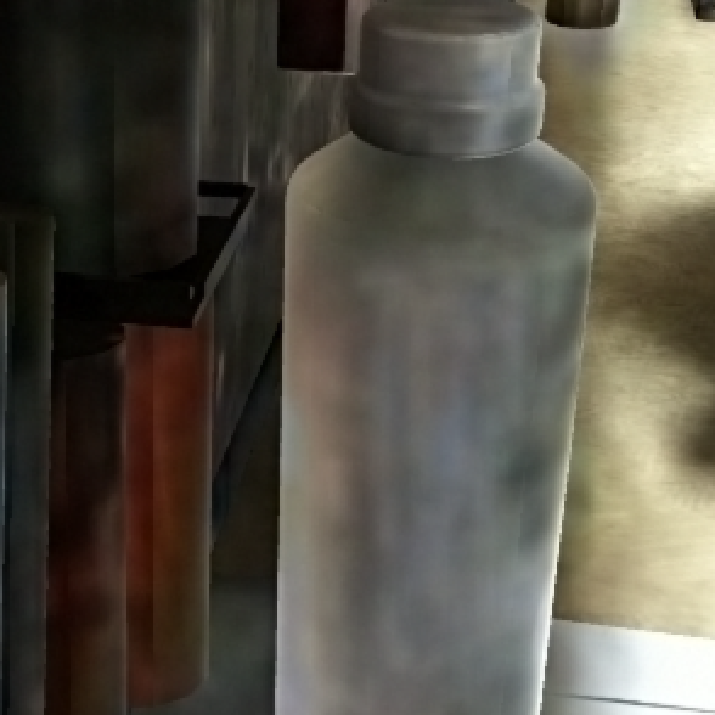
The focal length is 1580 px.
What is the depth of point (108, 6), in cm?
20.8
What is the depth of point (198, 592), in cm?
27.1
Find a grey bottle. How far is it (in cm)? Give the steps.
Location: (402, 580)
Edge pixels: (279, 457), (568, 463)
Size in pixels = √((568 - 279)² + (463 - 457)²) = 289 px
Actual size ≈ 4.9 cm
Distance = focal length · actual size / size in pixels = 1580 · 4.9 / 289 = 26.8 cm
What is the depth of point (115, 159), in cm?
21.6
